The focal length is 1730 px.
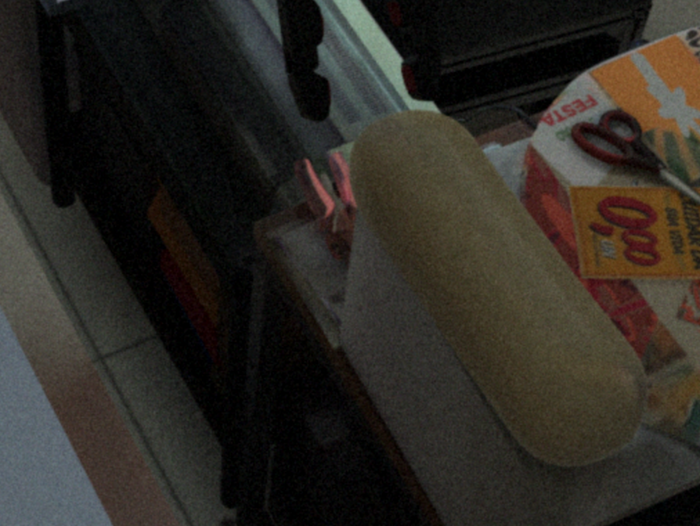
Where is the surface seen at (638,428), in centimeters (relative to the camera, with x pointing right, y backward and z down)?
(25.6, -154.6, 14.7)

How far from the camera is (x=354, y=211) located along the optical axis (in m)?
2.017

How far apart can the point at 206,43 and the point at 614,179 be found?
29.76 inches

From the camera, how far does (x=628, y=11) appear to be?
282.6 centimetres

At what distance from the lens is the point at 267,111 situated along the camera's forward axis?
2276 millimetres

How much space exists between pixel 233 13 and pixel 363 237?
0.684m

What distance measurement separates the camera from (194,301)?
248.1 centimetres

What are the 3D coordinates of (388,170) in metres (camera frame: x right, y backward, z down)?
(0.036, -1.628, -0.086)

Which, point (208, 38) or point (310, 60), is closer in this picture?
point (310, 60)

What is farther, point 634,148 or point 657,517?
point 634,148

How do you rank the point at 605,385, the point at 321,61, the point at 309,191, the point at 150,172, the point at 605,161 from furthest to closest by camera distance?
the point at 150,172 → the point at 321,61 → the point at 309,191 → the point at 605,161 → the point at 605,385

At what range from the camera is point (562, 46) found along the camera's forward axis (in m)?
2.967

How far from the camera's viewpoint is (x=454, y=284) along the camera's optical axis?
1571mm

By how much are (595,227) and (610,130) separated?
122 millimetres

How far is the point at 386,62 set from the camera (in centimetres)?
234.2

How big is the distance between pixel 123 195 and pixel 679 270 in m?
1.207

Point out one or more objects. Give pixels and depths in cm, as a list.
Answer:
- pale yellow rounded cylinder [547, 371]: 151.0 cm

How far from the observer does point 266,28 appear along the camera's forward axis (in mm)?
2306
